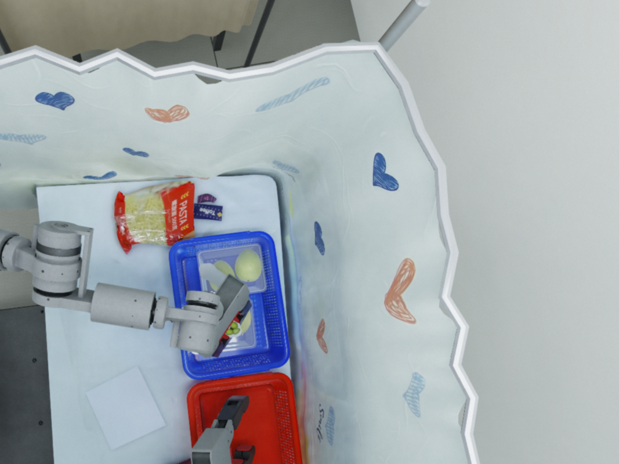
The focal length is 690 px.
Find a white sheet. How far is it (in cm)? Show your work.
Pixel: (113, 410)
Edges: (111, 379), (138, 437)
Apparent span = √((138 − 111)² + (437 − 379)²) = 64 px
Real span ≈ 16.4 cm
Depth = focal length × real span / apparent span = 690 × 16.4 / 64 = 176.8 cm
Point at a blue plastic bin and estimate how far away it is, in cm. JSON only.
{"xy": [263, 338], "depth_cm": 186.0}
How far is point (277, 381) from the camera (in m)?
1.784
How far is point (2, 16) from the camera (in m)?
1.887
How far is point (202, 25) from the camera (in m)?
2.243
